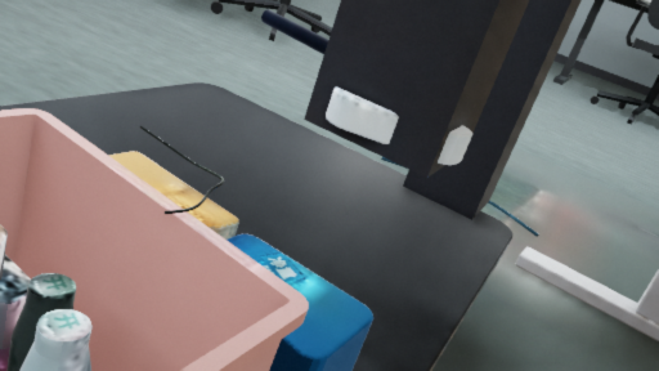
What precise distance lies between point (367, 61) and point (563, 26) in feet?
1.827

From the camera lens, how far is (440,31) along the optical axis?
0.544 m

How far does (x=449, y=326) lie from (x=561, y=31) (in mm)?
553

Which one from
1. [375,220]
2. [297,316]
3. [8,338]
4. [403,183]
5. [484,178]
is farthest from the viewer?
[403,183]

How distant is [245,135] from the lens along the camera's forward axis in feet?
3.688

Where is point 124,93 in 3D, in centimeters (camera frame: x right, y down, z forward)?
(-37.7, -16.9, 112.9)

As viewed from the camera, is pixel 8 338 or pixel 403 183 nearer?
pixel 8 338

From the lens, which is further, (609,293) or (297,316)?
(609,293)

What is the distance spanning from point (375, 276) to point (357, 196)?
24.6 cm

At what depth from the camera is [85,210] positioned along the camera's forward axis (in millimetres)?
543

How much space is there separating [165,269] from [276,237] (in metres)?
0.329

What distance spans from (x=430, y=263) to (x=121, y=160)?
1.525 ft

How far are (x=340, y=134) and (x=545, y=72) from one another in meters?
0.602

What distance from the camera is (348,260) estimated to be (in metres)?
0.821

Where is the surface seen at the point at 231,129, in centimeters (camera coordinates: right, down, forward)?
(-18.1, -10.3, 113.1)

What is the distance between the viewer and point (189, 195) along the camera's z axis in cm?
60.6

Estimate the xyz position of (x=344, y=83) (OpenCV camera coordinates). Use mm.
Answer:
(14, -99, 597)

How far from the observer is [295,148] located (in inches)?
45.06

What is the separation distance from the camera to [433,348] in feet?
2.291

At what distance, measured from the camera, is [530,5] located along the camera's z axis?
0.971 m

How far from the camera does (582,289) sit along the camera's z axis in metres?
1.285

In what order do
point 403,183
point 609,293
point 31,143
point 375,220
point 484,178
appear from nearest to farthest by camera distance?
point 31,143 → point 375,220 → point 484,178 → point 403,183 → point 609,293

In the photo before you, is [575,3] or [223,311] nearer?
[223,311]
